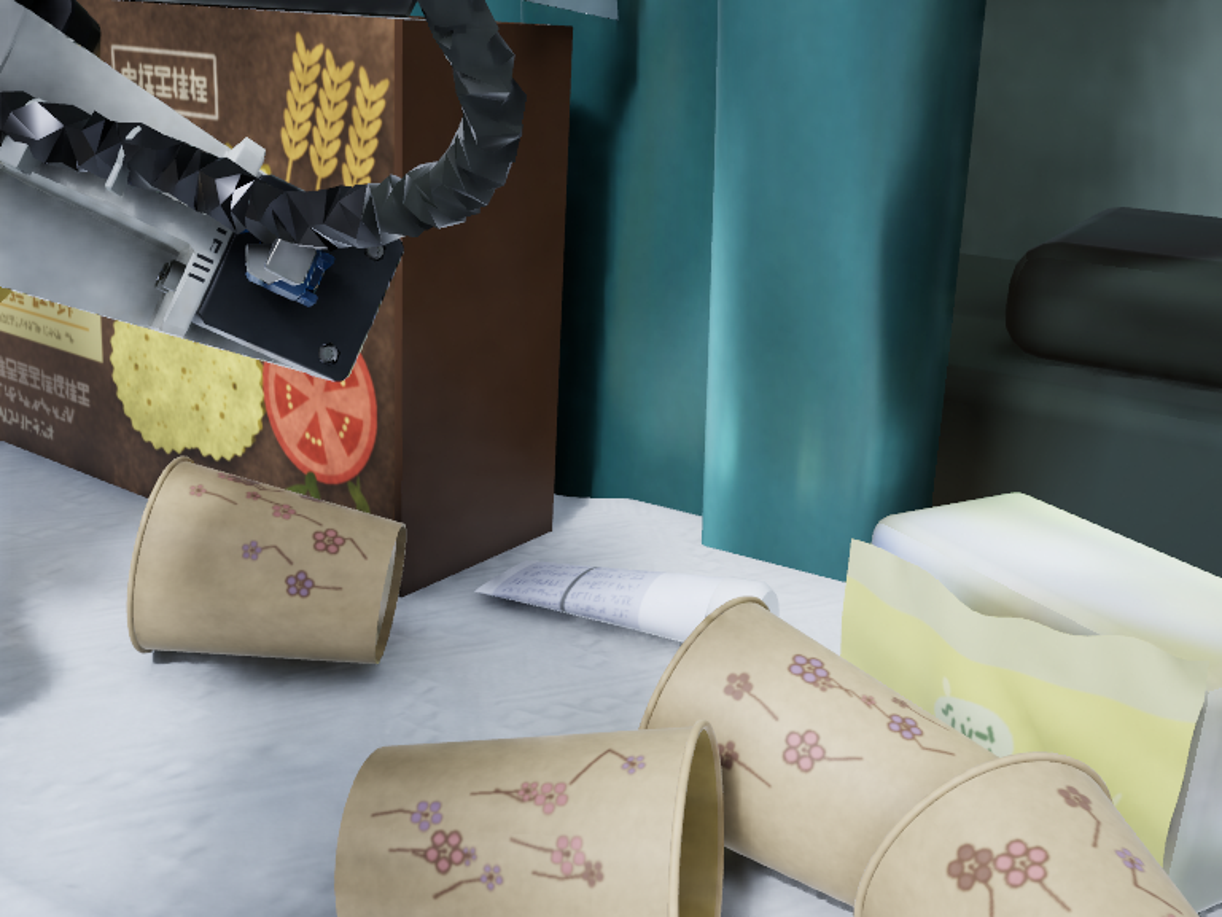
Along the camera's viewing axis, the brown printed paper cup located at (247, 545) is 0.442 m out.
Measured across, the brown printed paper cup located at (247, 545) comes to 0.059 m.
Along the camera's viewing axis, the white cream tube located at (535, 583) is 0.522 m out.
